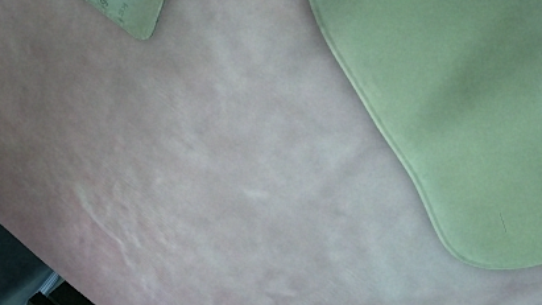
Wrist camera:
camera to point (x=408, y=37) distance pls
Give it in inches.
7.3 in
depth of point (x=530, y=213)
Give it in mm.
207 mm
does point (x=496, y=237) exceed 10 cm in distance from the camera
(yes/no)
Yes
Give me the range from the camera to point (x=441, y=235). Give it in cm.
23.5 cm
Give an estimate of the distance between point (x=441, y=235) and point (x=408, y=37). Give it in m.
0.134 m
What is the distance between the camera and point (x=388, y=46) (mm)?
192 mm
